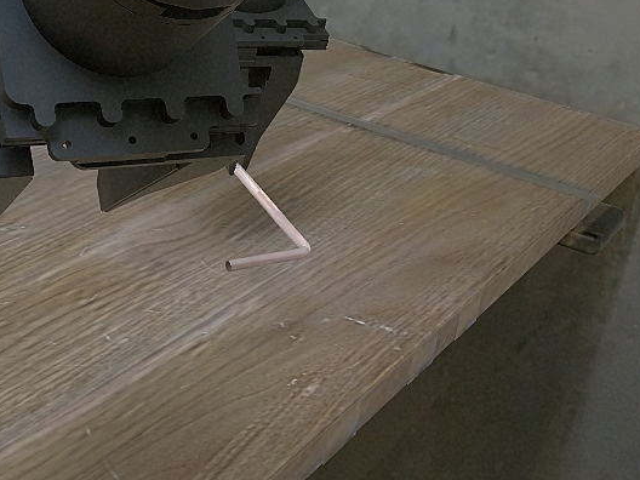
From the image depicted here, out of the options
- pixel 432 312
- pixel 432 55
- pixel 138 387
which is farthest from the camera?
pixel 432 55

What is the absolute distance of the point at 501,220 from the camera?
865 millimetres

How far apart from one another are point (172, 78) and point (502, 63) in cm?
87.1

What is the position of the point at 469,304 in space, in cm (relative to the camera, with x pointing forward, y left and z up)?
(73.9, -9.5, -4.1)

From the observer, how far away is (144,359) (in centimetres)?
61.9

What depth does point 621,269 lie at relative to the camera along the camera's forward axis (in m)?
1.181

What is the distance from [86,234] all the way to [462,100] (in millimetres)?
494

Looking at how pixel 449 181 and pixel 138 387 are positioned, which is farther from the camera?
pixel 449 181

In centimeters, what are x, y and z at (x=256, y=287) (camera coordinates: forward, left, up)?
(71.1, 3.9, -2.9)

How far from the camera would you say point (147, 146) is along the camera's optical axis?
349 mm

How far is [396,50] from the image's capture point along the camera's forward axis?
1.236 m

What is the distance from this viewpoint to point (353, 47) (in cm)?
123.9

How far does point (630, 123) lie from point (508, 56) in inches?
5.52

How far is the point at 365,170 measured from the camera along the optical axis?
3.012 ft

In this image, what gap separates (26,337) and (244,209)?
232 mm

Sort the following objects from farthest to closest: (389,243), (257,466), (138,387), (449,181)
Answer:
1. (449,181)
2. (389,243)
3. (138,387)
4. (257,466)

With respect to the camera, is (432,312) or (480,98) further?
(480,98)

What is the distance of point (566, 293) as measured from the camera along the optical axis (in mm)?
1219

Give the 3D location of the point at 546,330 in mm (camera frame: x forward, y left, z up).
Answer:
(1243, -242, -97)

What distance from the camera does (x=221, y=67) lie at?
36.0 centimetres

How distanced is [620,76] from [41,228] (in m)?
0.622

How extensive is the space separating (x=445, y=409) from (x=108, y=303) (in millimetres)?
736

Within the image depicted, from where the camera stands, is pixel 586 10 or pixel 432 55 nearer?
pixel 586 10
